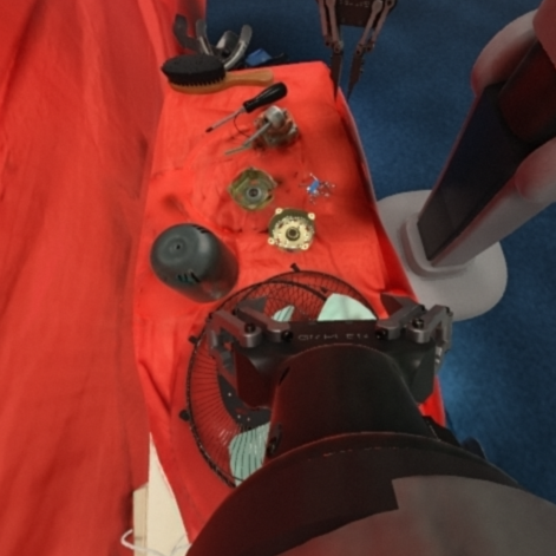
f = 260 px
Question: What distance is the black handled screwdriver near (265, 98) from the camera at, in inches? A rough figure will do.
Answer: Approx. 21 inches.

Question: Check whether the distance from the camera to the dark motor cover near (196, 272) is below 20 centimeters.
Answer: No.

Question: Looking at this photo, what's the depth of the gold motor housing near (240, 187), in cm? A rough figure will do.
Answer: Approx. 51 centimeters.

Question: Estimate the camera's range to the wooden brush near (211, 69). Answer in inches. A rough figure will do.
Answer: Approx. 21 inches.

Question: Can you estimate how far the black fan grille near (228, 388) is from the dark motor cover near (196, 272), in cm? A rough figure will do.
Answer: Approx. 16 centimeters.

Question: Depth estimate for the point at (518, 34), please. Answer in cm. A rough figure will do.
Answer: Approx. 30 centimeters.

